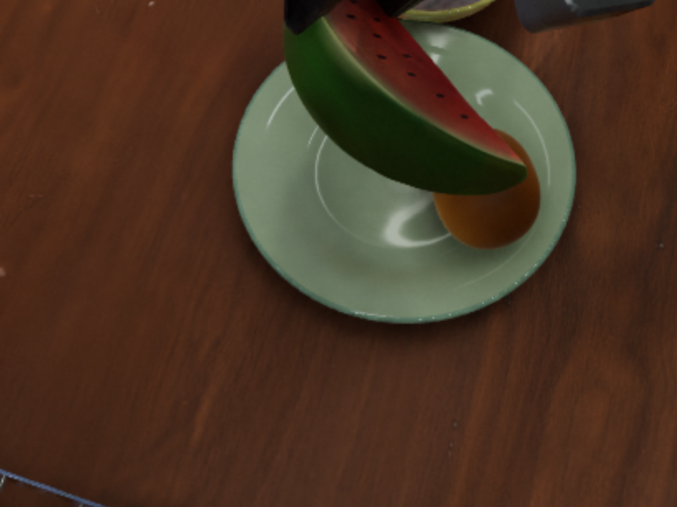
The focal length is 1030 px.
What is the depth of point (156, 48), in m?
0.630
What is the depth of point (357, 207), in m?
0.561
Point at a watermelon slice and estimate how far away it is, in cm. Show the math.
Position in the image: (385, 85)
Edges: (313, 23), (465, 194)
Apparent span = √((465 - 313)² + (194 - 23)²) = 229 px
Actual span ≈ 9.7 cm
Distance = focal length × actual span / apparent span = 1030 × 9.7 / 229 = 43.6 cm
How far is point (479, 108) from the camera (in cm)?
58.7
